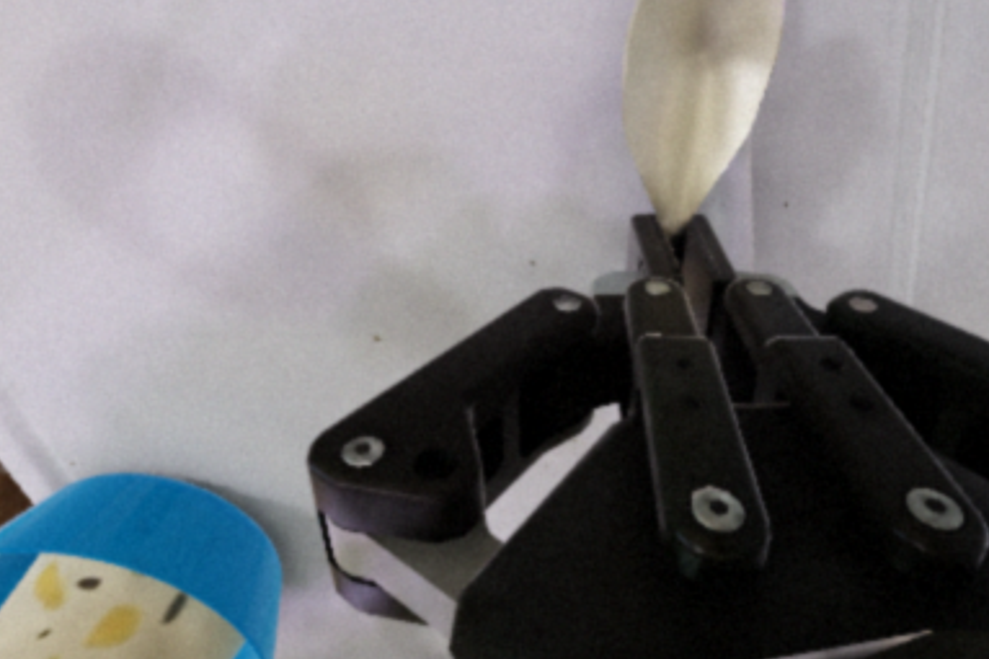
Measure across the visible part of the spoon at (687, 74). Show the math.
True span ≈ 3.3 cm
Opposite edges: (624, 54), (761, 99)
Span in the image = √((761 - 624)² + (99 - 54)²) = 144 px
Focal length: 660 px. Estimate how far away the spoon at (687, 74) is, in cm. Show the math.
Depth = focal length × true span / span in the image = 660 × 3.3 / 144 = 15.1 cm
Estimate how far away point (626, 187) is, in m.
0.193
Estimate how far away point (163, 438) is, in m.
0.243
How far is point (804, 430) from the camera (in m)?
0.095
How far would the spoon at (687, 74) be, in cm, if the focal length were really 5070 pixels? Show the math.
Depth = focal length × true span / span in the image = 5070 × 3.3 / 144 = 116.2 cm
